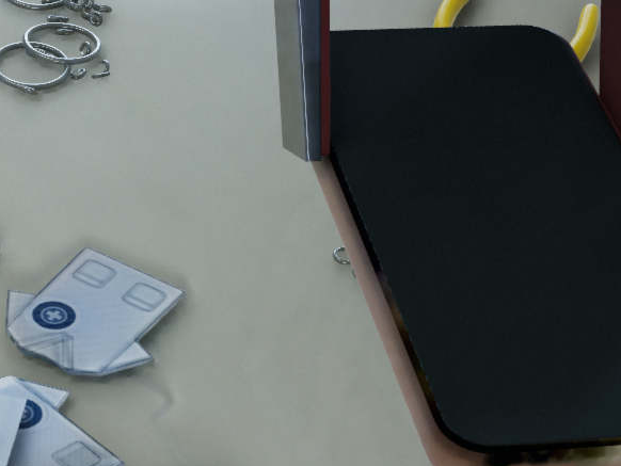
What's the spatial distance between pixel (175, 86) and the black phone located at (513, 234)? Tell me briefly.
Close to 28.6cm.
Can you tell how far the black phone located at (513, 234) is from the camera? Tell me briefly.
Roughly 55.0cm from the viewpoint.
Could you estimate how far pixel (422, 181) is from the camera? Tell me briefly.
Looks like 56.1cm.
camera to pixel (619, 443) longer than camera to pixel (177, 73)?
Nope.
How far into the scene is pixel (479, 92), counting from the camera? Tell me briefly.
Somewhere near 59.2cm.
